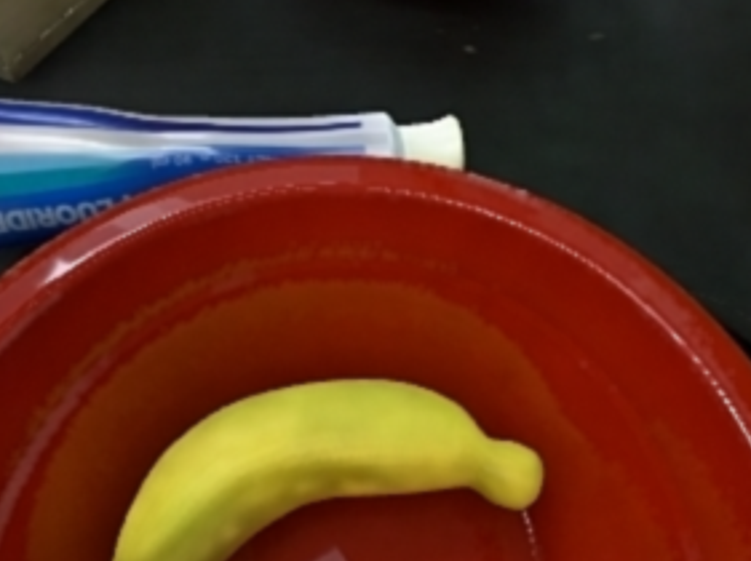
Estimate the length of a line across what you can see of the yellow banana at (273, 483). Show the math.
True size: about 7.9 cm
Opposite edges: (123, 525), (477, 427)
Apparent size = sqrt((477 - 123)^2 + (525 - 427)^2) = 367 px
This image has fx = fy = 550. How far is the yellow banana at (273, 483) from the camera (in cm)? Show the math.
Depth = focal length * true size / apparent size = 550 * 7.9 / 367 = 11.8 cm
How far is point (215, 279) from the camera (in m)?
0.129
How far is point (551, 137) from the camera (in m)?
0.215
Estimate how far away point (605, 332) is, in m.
0.123
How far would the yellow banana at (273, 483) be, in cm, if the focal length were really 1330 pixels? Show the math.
Depth = focal length * true size / apparent size = 1330 * 7.9 / 367 = 28.6 cm
